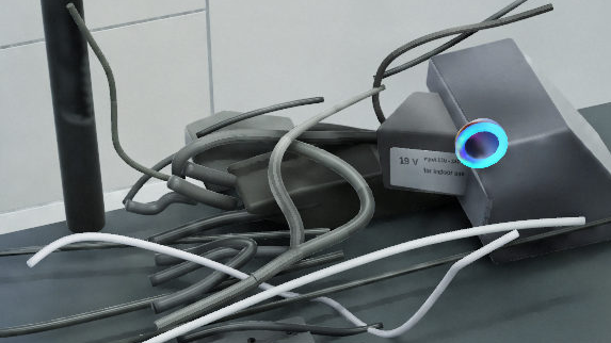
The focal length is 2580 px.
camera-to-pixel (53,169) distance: 8.1 feet.
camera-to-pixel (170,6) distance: 7.8 feet.
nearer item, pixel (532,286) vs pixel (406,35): Pixel (532,286).
